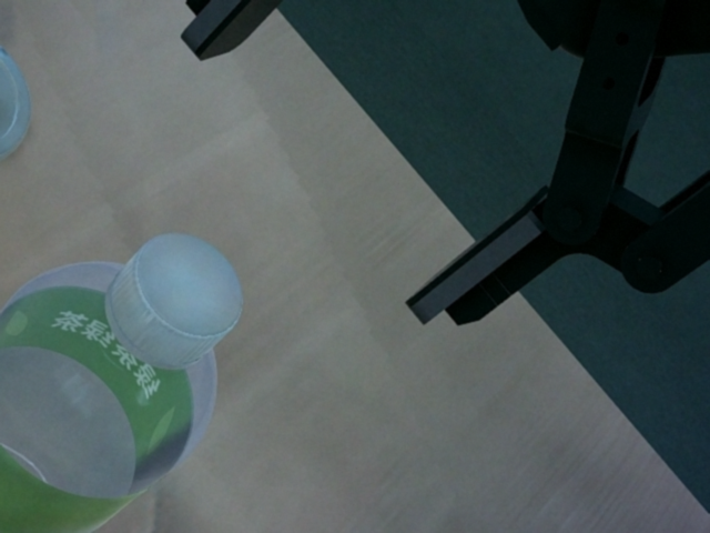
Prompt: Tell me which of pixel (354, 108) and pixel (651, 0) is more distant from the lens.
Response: pixel (354, 108)

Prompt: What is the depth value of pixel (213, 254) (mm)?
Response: 328 millimetres

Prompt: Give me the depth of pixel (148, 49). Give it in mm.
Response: 580 millimetres

